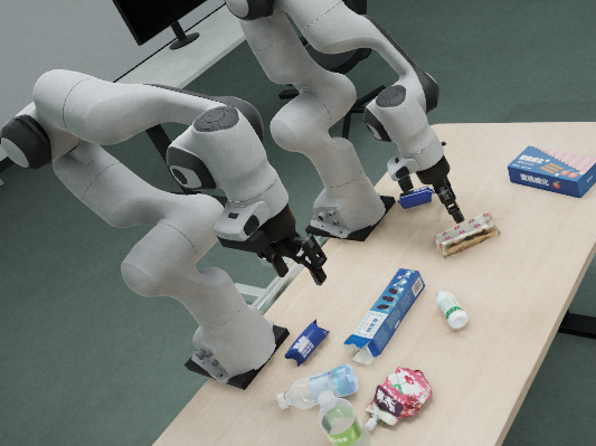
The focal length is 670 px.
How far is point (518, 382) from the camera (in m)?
1.221
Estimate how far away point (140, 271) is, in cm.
126.6
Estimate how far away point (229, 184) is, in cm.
102.3
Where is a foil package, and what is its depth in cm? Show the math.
Location: (457, 239)
Edge pixels: (437, 249), (493, 222)
Span in pixels = sqrt((493 - 437)**2 + (249 - 222)**2) = 62 px
Actual span ~ 14.7 cm
Depth = focal length * actual span / span in pixels = 670 * 14.7 / 62 = 158.9 cm
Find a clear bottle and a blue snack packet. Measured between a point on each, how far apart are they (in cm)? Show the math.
Clear bottle: pixel (340, 430), depth ~ 115.0 cm
Blue snack packet: pixel (303, 347), depth ~ 145.3 cm
Gap in the image plane ~ 12.5 cm
Depth gap = 145.3 - 115.0 = 30.3 cm
Total distance = sqrt(gap in the image plane**2 + depth gap**2) = sqrt(12.5**2 + 30.3**2) = 32.8 cm
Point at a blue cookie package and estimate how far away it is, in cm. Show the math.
Location: (371, 345)
Edge pixels: (352, 361), (419, 272)
Span in pixels = sqrt((419 - 352)**2 + (361 - 272)**2) = 111 px
Actual span ~ 24.6 cm
Depth = focal length * actual span / span in pixels = 670 * 24.6 / 111 = 148.5 cm
